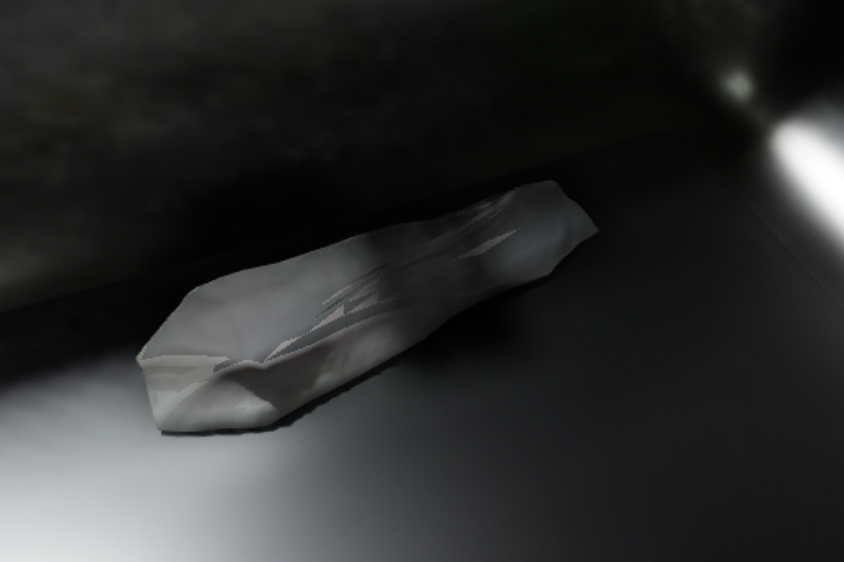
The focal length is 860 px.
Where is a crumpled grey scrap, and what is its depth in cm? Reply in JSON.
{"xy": [254, 339], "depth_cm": 12.8}
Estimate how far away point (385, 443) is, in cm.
13.8
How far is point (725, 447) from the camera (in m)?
0.15
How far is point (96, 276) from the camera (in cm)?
14.7
